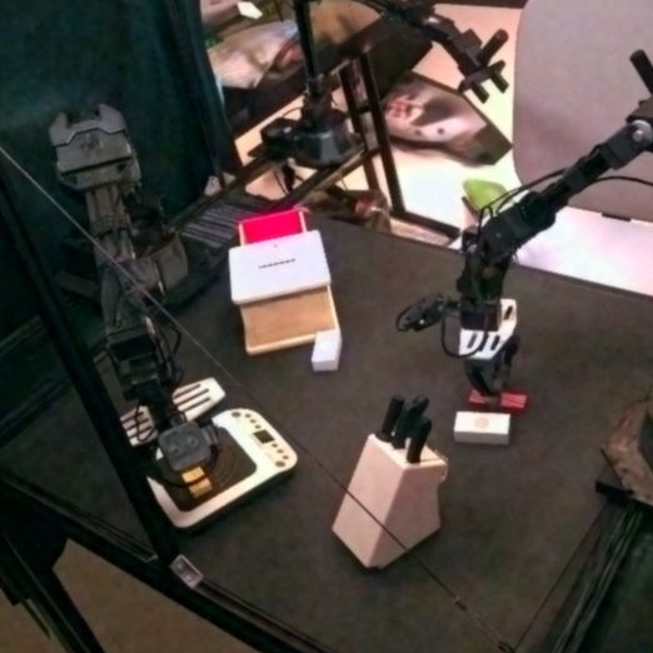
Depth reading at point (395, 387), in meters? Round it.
Roughly 1.2 m from the viewpoint.
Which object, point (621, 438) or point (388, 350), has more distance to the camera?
The more distant is point (388, 350).
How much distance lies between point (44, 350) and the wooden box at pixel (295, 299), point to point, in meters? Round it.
About 0.5 m.
